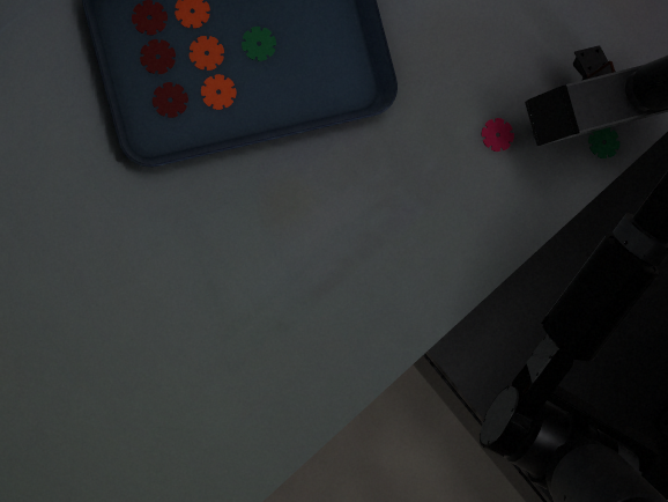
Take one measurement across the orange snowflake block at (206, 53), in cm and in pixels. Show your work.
True span ≈ 2.9 cm
Edges: (189, 53), (220, 53)
Span in pixels = 220 - 189 = 31 px
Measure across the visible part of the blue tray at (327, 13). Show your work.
True span ≈ 27.1 cm
Edges: (100, 74), (378, 9)
Span in pixels = sqrt((378 - 100)^2 + (74 - 9)^2) = 285 px
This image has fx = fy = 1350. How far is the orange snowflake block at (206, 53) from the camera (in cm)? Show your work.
Distance from the camera = focal length * true span / span in pixels = 1350 * 2.9 / 31 = 126.3 cm
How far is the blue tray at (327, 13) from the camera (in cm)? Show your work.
Distance from the camera = focal length * true span / span in pixels = 1350 * 27.1 / 285 = 128.4 cm
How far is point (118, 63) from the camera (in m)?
1.259
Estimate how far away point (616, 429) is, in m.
1.151
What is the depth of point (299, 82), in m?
1.297
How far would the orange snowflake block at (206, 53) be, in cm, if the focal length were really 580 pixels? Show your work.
Distance from the camera = focal length * true span / span in pixels = 580 * 2.9 / 31 = 54.3 cm
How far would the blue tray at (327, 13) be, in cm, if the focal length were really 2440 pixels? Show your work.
Distance from the camera = focal length * true span / span in pixels = 2440 * 27.1 / 285 = 232.0 cm
